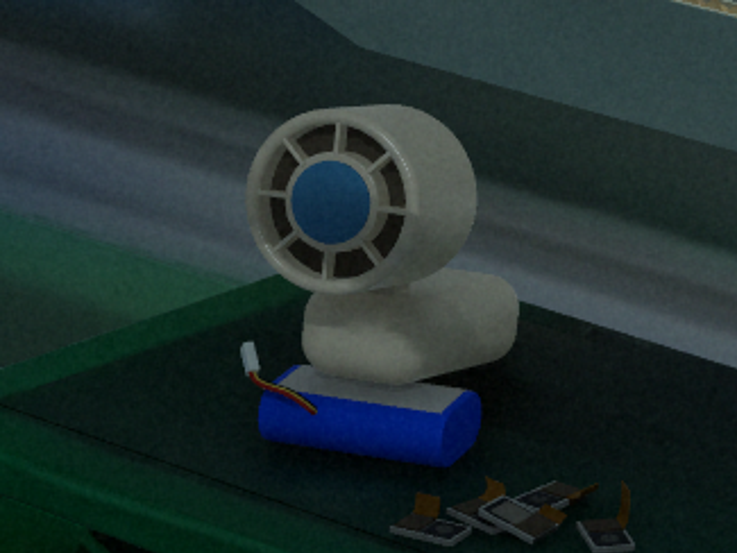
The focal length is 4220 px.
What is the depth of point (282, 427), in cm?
142.4
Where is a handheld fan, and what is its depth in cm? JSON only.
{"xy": [316, 202], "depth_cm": 137.8}
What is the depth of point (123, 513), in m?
1.392
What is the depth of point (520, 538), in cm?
136.4
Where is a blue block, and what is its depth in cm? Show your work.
Position in the image: (336, 406)
Edges: (263, 392), (475, 438)
Apparent span = sqrt((475 - 263)^2 + (438 - 392)^2) = 217 px
Physical span: about 7.3 cm
Distance from the camera = focal length * physical span / apparent span = 4220 * 7.3 / 217 = 142.0 cm
